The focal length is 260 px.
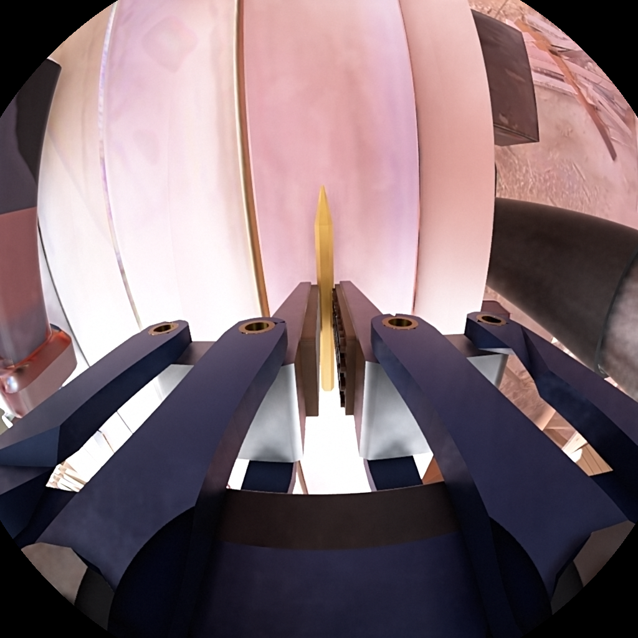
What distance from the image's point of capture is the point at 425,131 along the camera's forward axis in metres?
0.088

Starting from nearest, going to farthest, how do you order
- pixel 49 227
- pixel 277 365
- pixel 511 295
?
pixel 277 365
pixel 49 227
pixel 511 295

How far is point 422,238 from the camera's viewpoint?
11.1 cm

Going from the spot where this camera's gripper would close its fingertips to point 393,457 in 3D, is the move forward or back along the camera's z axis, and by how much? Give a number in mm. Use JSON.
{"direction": "back", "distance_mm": 57}

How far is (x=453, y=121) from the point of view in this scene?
3.30 inches

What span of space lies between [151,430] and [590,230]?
314mm

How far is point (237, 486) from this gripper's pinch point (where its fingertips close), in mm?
209

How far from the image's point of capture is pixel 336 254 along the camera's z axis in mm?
108

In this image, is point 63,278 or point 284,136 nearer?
point 284,136

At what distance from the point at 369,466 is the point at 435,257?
0.103m

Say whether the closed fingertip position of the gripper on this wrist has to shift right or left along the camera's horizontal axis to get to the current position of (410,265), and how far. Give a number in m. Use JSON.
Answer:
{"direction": "right", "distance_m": 0.038}

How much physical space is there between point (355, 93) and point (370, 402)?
0.354ft

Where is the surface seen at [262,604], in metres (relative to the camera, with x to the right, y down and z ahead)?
(-0.003, 0.017, 0.009)

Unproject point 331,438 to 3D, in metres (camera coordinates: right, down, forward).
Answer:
(0.008, 0.083, 0.167)

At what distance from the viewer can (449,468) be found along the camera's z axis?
0.64 inches

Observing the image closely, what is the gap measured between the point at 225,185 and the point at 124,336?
106mm

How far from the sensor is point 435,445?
19 millimetres

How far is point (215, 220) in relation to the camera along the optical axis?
98 millimetres

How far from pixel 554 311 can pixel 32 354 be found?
1.399 feet

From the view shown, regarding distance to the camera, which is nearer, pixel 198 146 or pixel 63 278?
pixel 198 146

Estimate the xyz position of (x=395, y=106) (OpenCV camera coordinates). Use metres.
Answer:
(0.031, -0.085, 0.076)

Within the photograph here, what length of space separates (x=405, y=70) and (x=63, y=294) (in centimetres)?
22.3

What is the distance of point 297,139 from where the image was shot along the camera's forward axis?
0.277ft

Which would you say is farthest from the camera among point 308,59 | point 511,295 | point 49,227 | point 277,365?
point 511,295

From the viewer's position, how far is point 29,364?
0.081 metres

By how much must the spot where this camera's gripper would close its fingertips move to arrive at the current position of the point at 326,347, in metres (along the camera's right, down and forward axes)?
(0.000, 0.015, 0.007)

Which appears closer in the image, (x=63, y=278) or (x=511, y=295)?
(x=63, y=278)
